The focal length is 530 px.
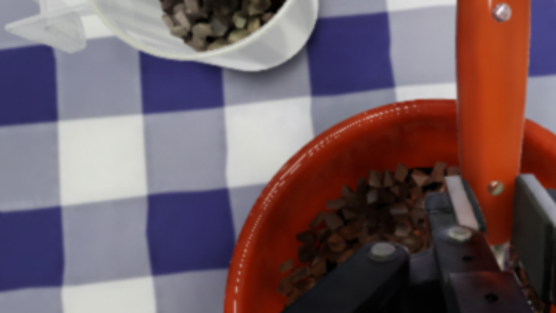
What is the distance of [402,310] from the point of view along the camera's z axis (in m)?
0.11

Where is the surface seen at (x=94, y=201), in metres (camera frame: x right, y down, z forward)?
(-0.088, 0.021, 0.289)

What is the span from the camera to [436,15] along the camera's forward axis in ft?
0.83

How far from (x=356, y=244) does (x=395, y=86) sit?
79 mm

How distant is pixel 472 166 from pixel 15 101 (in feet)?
0.80

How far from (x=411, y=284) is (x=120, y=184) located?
8.04 inches

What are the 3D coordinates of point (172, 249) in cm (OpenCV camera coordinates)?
(-4.9, 4.5, 28.0)

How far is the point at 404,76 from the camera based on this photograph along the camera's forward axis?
0.843ft

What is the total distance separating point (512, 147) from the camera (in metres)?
0.14

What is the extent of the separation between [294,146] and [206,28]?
0.07 meters

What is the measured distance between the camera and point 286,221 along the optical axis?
0.23m

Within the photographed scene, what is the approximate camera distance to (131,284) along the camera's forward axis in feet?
0.93

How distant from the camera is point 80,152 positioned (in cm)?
29.2

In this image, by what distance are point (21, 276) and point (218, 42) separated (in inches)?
6.15

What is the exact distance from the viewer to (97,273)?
0.29 metres

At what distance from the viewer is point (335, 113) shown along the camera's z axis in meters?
0.26

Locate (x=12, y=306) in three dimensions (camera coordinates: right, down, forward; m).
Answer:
(-0.126, 0.072, 0.297)
